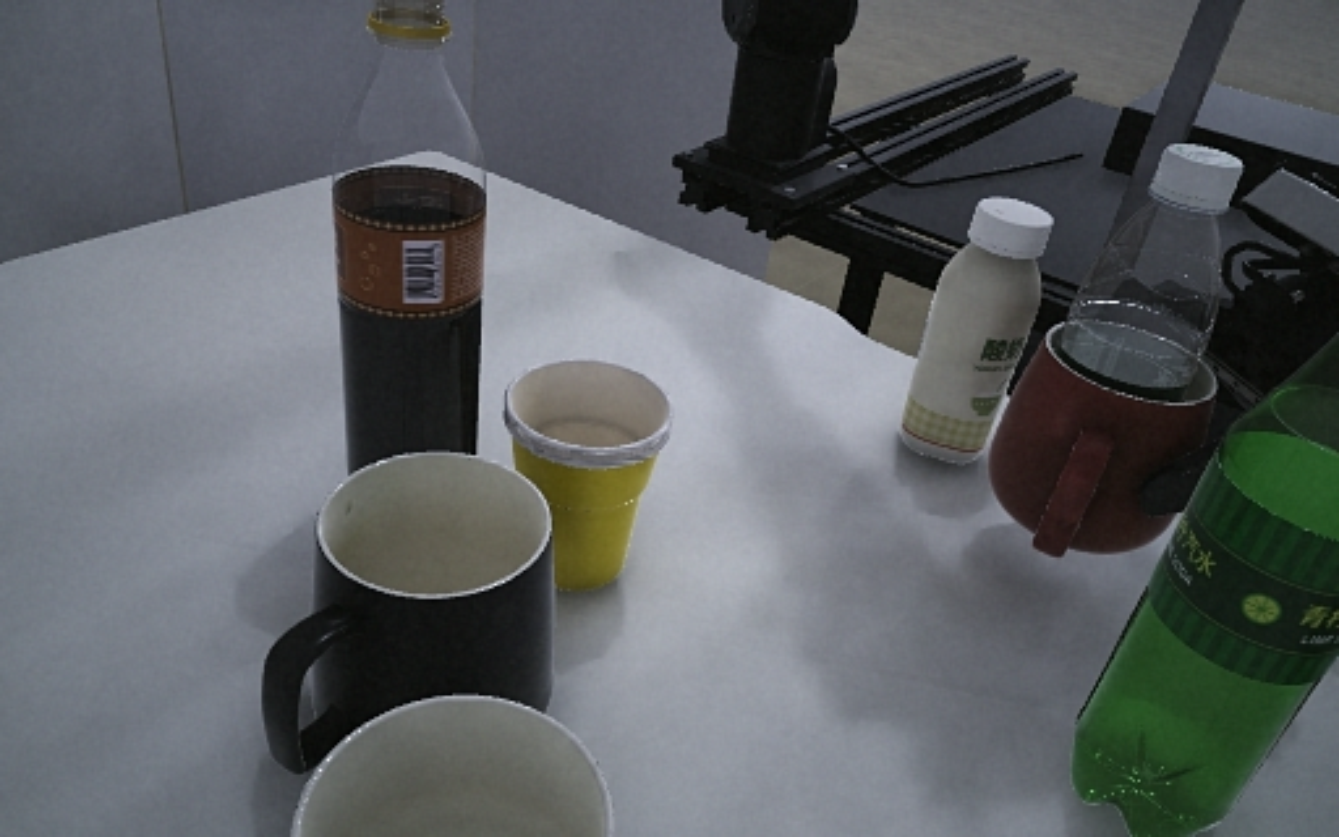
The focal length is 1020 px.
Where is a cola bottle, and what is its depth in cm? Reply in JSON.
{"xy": [419, 343], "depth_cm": 43.2}
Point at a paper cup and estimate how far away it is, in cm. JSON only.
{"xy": [542, 406], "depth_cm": 47.3}
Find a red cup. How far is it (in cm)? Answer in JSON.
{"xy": [1107, 448], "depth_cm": 44.0}
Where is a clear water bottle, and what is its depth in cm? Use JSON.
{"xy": [1136, 323], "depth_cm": 43.9}
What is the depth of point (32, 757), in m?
0.366
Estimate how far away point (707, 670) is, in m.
0.442
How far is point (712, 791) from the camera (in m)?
0.391
